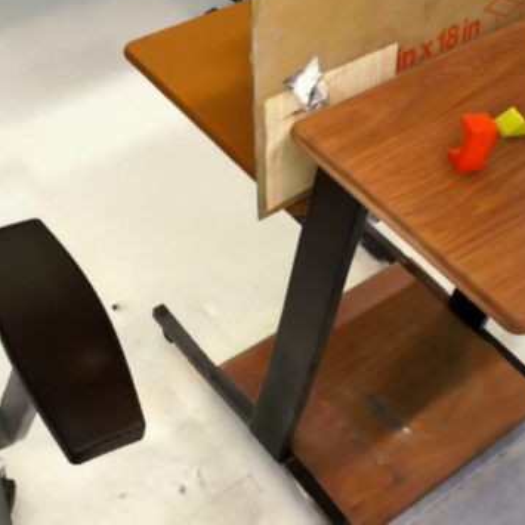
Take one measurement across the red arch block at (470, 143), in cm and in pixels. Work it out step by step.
Physical size ≈ 6.8 cm
Opposite edges: (460, 171), (484, 112)
Size in the image = sqrt((484 - 460)^2 + (171 - 112)^2) = 64 px
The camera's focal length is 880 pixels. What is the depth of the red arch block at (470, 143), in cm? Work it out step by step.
Depth = focal length * physical size / size in the image = 880 * 6.8 / 64 = 93.5 cm
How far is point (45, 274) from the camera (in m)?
0.766
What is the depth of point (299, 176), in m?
1.093
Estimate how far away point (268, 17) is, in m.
0.952
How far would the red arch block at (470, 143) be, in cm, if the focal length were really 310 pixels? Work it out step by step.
Depth = focal length * physical size / size in the image = 310 * 6.8 / 64 = 32.9 cm
